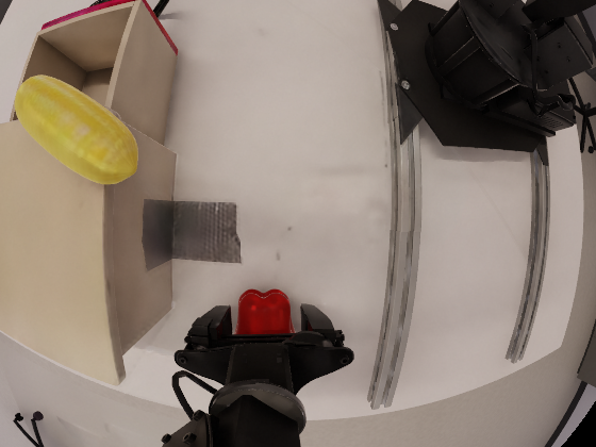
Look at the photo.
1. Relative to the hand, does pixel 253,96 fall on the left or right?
Left
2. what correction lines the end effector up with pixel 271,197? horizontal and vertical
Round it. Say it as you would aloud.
Right: one centimetre; up: nine centimetres
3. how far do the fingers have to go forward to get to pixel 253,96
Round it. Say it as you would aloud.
Two centimetres
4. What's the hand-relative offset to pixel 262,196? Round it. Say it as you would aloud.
Left: zero centimetres; up: ten centimetres; forward: two centimetres
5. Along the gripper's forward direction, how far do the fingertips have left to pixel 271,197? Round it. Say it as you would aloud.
Two centimetres
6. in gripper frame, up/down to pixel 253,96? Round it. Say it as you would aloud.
Up: eighteen centimetres
